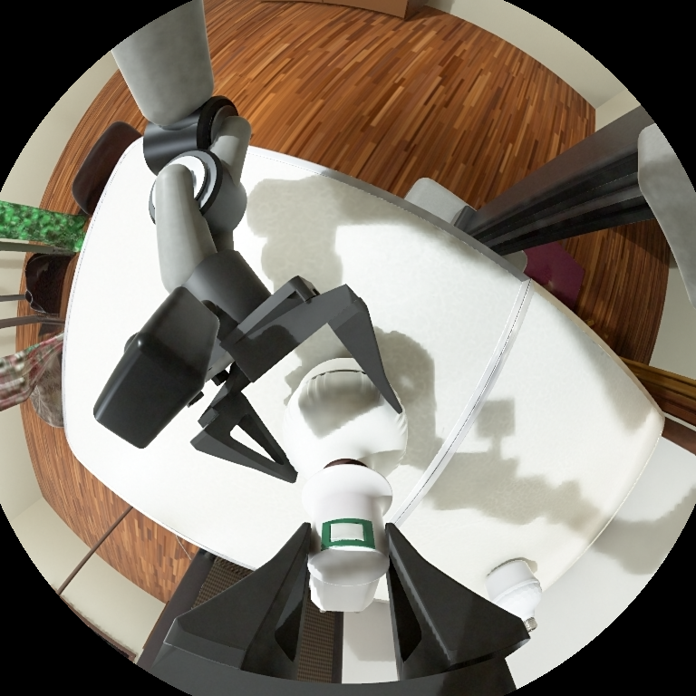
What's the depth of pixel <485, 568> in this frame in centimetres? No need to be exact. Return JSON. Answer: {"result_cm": 32}
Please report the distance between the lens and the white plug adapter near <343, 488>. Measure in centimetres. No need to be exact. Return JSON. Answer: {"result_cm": 11}
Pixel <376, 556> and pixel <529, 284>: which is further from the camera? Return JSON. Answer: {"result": "pixel <529, 284>"}
